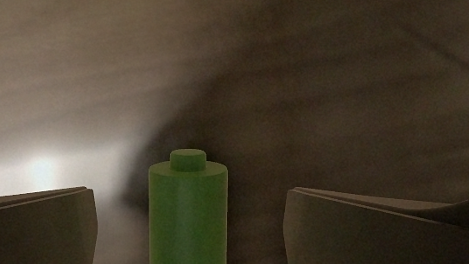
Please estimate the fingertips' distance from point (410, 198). 51 mm
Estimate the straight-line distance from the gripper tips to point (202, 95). 25 mm
